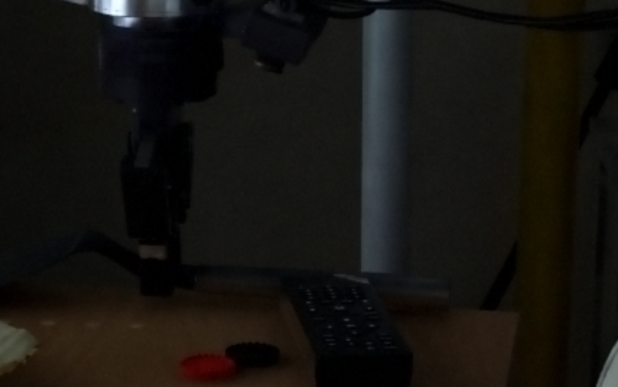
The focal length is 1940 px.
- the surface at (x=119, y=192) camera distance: 2.93 m
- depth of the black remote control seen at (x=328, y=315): 1.13 m
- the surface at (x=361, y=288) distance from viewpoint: 1.19 m
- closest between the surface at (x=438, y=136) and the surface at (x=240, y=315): The surface at (x=240, y=315)
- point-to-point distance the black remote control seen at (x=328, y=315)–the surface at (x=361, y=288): 0.06 m
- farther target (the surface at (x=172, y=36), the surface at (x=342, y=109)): The surface at (x=342, y=109)
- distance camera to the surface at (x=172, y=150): 1.21 m
